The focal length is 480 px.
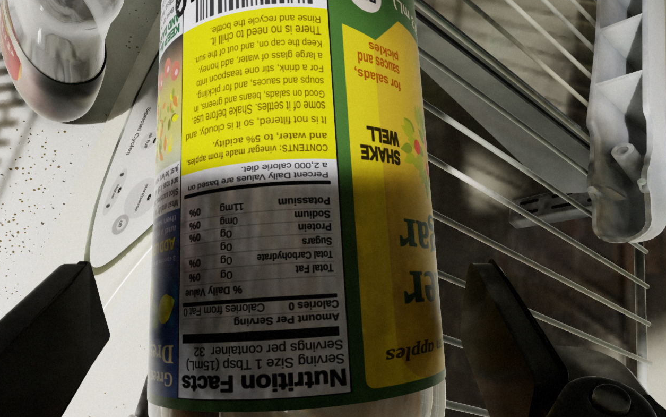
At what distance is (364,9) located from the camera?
0.105 metres

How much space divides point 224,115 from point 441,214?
0.452 ft

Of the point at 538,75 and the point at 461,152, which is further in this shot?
the point at 461,152

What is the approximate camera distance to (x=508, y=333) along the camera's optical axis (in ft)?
0.279

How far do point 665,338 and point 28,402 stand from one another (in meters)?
0.373

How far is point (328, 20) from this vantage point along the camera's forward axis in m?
0.100

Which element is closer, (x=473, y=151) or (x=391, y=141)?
(x=391, y=141)

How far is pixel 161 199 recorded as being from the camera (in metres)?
0.105

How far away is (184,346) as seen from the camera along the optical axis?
9.2 cm

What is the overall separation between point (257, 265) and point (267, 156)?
2.1 cm

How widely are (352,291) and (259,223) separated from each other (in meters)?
0.022

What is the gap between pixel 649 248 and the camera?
0.354 m

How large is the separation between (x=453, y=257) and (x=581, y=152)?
20.6cm

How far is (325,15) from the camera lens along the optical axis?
0.330 ft

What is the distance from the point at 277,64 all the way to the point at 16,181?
38.2cm

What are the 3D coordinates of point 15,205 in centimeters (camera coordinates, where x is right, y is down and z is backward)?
(-25.5, -0.3, -38.6)

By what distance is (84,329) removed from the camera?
0.338ft

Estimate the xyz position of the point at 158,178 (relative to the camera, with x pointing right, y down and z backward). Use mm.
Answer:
(-39, -7, -108)

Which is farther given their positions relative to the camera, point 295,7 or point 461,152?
point 461,152

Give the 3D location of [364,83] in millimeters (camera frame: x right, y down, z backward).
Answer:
(7, -26, -101)

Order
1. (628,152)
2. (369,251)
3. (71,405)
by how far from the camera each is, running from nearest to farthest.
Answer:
(369,251)
(628,152)
(71,405)

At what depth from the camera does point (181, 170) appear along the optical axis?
100mm

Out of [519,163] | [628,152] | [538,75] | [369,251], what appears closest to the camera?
[369,251]
